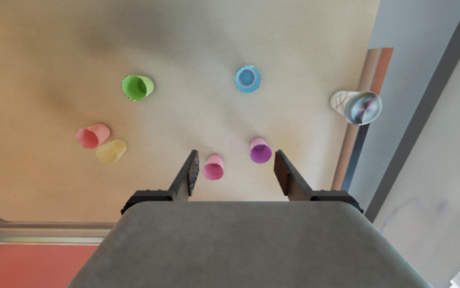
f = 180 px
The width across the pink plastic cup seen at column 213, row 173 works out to 77 mm.
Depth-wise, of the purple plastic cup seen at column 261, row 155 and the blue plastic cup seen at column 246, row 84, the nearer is the blue plastic cup.
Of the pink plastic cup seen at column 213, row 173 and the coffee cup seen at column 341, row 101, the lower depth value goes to the coffee cup.
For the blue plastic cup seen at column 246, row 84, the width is 77 mm.
